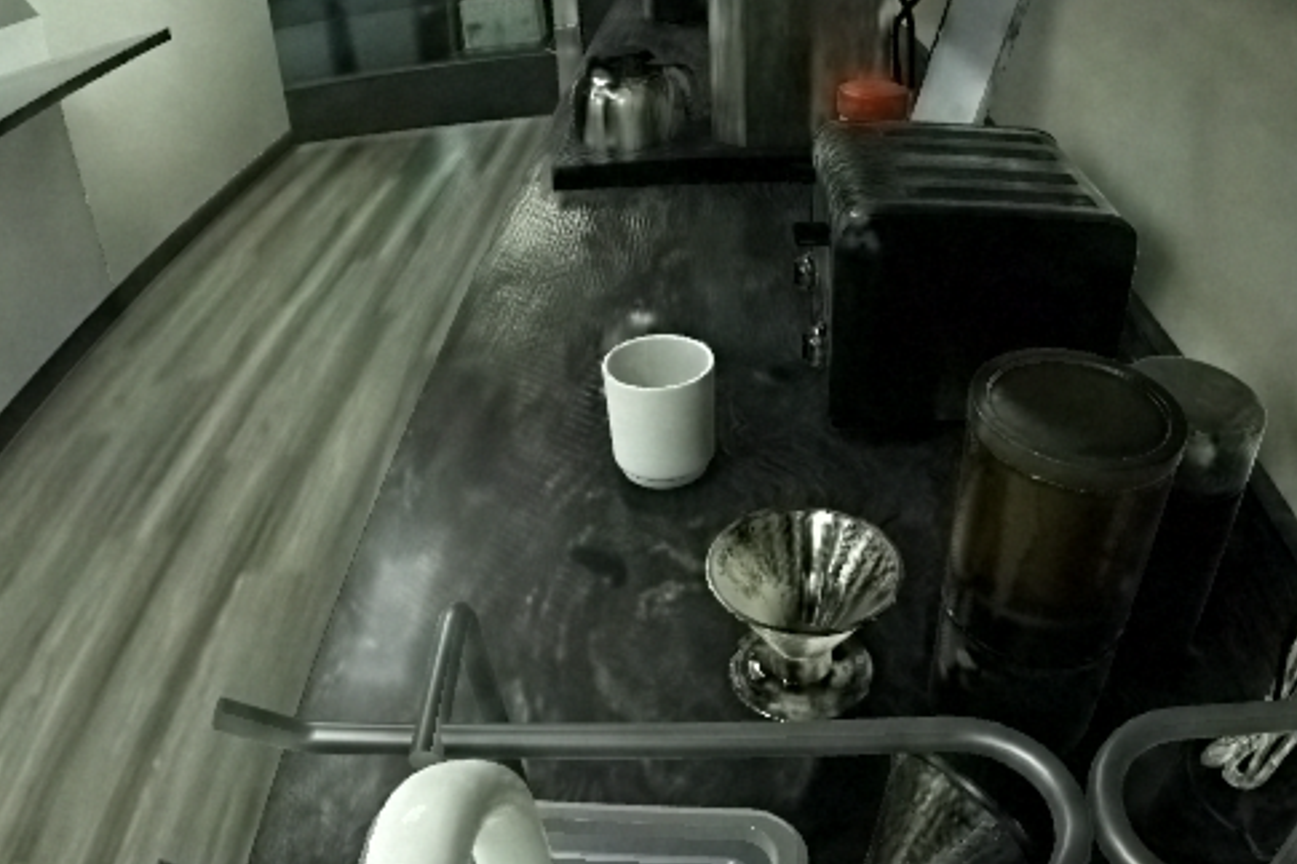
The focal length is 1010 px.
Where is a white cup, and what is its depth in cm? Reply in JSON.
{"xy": [675, 389], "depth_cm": 67.2}
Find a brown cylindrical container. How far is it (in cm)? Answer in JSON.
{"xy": [1063, 429], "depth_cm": 42.8}
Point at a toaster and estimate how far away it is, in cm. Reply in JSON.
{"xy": [910, 201], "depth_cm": 68.0}
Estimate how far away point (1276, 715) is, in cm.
12.0
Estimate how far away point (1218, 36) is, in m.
0.560
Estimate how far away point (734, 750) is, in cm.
12.1
